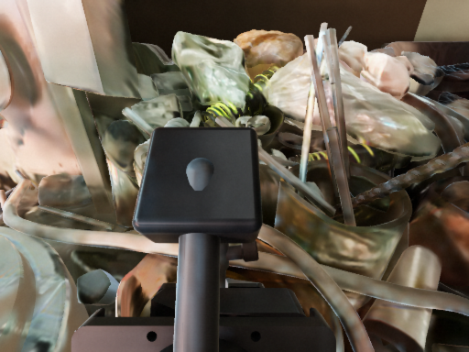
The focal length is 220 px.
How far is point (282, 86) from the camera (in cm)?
38.4
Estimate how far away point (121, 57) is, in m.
0.322
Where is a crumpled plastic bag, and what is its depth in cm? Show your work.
Location: (201, 54)
Opposite edges: (176, 65), (250, 79)
Size in pixels = √((250 − 176)² + (79 − 65)²) = 75 px
Actual size ≈ 12.6 cm
Depth = focal length × actual size / size in pixels = 220 × 12.6 / 75 = 37.0 cm
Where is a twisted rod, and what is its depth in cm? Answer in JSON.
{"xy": [437, 167], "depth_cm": 21.5}
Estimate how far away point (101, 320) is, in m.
0.090
